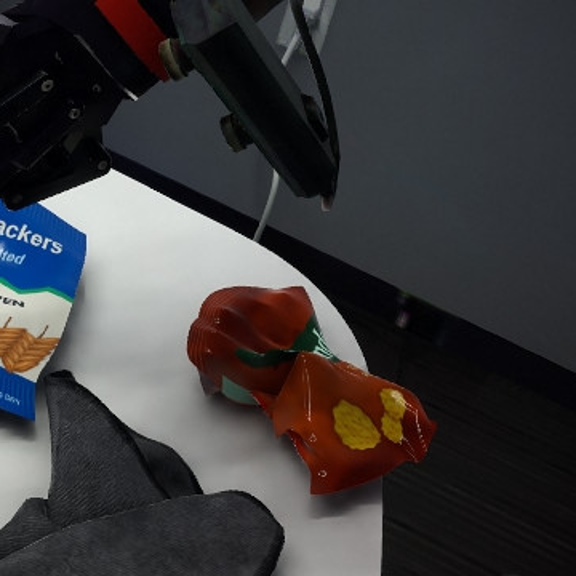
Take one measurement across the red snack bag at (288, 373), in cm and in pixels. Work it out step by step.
Physical size ≈ 14.6 cm
Edges: (208, 296), (389, 471)
Size in the image = √((389 - 208)² + (471 - 296)²) = 252 px
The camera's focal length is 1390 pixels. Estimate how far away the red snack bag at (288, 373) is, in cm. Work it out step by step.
Distance from the camera = focal length · physical size / size in the image = 1390 · 14.6 / 252 = 80.5 cm
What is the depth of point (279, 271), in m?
0.94
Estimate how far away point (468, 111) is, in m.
1.99
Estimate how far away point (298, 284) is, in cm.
93.5
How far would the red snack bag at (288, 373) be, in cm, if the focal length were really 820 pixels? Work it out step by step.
Distance from the camera = focal length · physical size / size in the image = 820 · 14.6 / 252 = 47.5 cm
